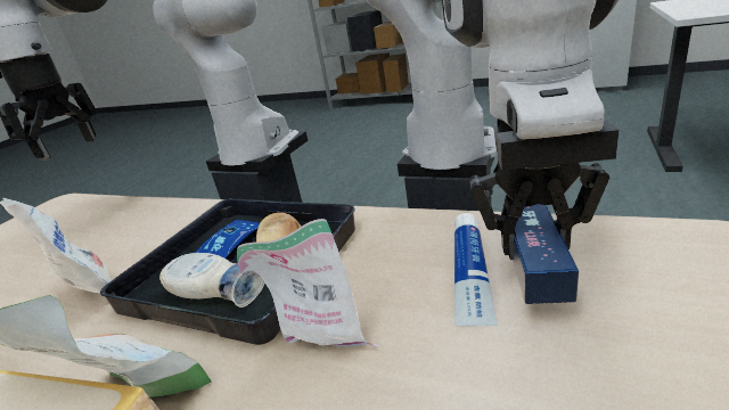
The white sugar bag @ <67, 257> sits 55.8cm from the camera.
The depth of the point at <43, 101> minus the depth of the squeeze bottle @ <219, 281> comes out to 17.1cm.
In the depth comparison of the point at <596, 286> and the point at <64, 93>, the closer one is the point at <596, 286>.
